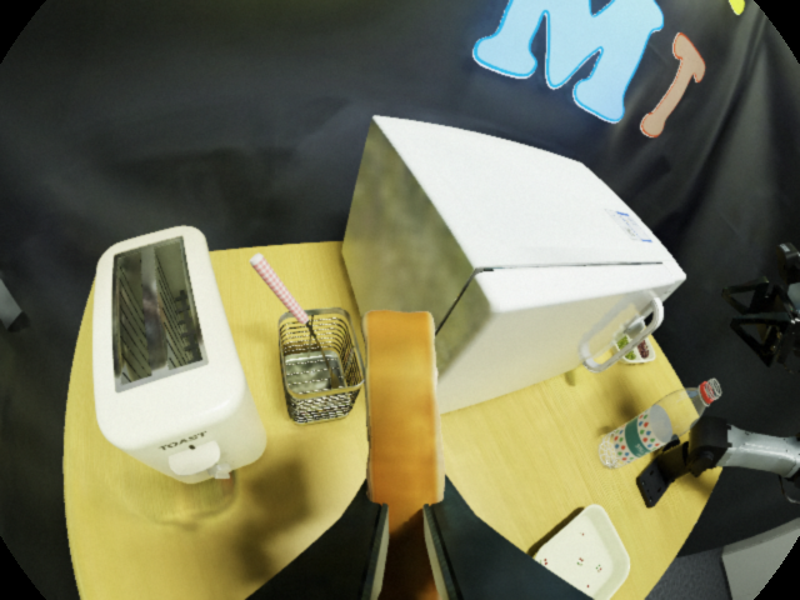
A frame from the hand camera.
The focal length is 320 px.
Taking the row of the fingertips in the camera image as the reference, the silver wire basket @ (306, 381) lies above it.
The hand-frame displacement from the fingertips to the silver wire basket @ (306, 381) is 10.8 centimeters left, 12.1 centimeters down and 26.2 centimeters forward.
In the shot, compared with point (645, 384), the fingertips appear lower.
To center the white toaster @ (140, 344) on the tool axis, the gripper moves 26.0 centimeters left and 3.7 centimeters down.
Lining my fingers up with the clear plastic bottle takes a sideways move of 35.4 centimeters right.
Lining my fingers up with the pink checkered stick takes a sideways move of 12.7 centimeters left.
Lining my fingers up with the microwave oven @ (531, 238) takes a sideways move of 11.2 centimeters right.
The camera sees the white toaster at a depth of 24.7 centimeters.
